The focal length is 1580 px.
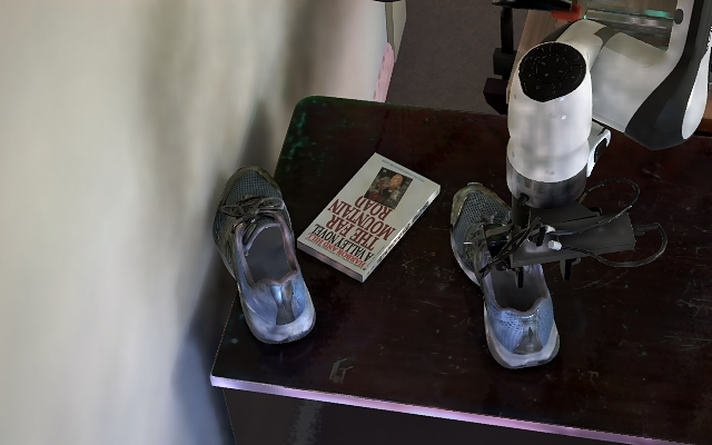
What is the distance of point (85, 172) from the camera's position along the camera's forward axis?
1.587m

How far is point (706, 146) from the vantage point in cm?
212.1

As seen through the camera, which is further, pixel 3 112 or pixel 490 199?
pixel 490 199

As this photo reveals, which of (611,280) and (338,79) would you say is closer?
(611,280)

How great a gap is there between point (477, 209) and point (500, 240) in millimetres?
215

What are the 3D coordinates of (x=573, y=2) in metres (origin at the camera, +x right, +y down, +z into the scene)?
(0.316, -0.319, 2.292)

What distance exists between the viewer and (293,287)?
6.256 ft

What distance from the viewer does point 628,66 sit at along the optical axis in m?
1.649

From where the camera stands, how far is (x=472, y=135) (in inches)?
85.05

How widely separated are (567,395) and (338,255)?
0.348 meters

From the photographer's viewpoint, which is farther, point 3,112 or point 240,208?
point 240,208

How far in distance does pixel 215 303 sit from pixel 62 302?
585 mm

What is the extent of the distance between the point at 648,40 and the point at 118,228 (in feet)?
2.996

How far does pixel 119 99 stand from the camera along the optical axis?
5.473ft

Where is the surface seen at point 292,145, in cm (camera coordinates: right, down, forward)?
(-8.8, -10.6, 217.0)

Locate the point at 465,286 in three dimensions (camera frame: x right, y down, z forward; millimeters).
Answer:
(139, 81, 2001)

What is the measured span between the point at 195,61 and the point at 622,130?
0.551 m

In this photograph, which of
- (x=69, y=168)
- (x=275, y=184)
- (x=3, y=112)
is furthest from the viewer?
(x=275, y=184)

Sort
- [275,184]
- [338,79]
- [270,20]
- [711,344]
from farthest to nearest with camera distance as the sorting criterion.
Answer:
[338,79] > [270,20] > [275,184] > [711,344]

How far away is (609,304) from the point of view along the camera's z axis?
1.970 m

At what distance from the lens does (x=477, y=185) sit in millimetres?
2035

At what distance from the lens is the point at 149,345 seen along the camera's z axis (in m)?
1.860

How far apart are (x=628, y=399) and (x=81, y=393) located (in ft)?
2.154
